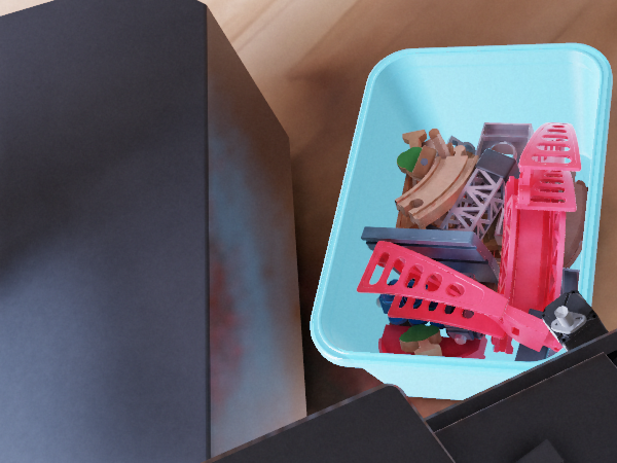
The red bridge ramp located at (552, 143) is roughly 2.0 inches across.
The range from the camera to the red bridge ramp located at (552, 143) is 36.1 inches.
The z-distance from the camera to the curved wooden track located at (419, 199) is 38.2 inches.
